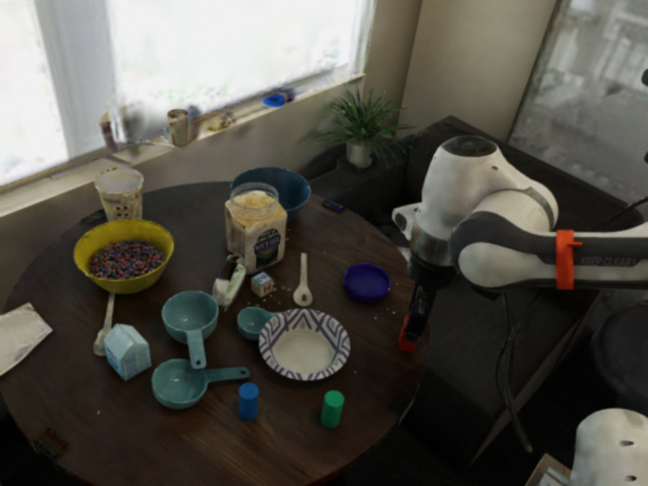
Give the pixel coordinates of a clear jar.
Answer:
(265, 221)

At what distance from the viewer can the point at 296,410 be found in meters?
0.842

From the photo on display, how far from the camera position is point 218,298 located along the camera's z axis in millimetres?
957

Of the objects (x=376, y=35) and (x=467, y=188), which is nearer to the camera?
(x=467, y=188)

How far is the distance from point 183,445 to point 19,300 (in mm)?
425

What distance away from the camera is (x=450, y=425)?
5.917 ft

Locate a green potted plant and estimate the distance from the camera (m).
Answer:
(358,128), 2.102 m

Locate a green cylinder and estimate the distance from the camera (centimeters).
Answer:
[331,406], 78.4 centimeters

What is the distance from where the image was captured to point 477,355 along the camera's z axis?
177.6 cm

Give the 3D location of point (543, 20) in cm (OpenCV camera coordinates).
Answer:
(85.5, -86.5, 209.7)

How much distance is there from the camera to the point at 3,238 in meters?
1.474

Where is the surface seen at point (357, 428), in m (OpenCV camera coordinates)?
(0.051, 0.284, 0.828)

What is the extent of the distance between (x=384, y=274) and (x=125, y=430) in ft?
1.799

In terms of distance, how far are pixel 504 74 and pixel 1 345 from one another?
2.117m

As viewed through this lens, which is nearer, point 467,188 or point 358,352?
point 467,188

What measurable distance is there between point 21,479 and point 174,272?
1237mm

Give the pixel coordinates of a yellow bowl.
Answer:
(82,249)

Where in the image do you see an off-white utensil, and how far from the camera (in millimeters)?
(101, 336), 908 millimeters

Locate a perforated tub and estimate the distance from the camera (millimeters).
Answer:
[123, 195], 1028 millimeters

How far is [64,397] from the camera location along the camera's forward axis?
0.820 m

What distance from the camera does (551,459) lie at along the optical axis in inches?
43.47

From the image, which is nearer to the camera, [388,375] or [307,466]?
[307,466]

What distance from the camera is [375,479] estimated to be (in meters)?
1.880
